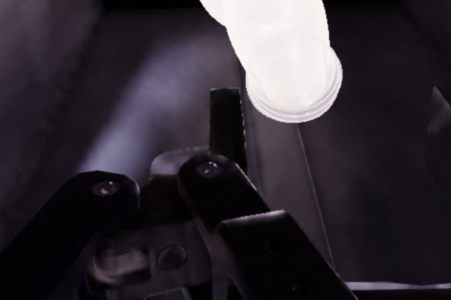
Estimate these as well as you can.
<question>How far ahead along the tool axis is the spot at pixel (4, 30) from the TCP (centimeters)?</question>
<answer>7.3 cm</answer>
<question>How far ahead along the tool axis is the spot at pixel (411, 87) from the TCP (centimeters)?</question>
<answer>13.9 cm</answer>
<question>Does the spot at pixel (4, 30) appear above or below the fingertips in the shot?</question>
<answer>above</answer>
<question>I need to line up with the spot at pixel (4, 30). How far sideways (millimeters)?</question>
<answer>left 103 mm</answer>
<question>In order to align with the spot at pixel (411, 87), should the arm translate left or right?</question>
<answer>right</answer>
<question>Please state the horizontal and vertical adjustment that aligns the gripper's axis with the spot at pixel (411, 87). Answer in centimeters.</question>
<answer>right 6.4 cm, then down 5.1 cm</answer>
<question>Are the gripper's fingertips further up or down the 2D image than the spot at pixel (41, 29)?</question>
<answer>down</answer>
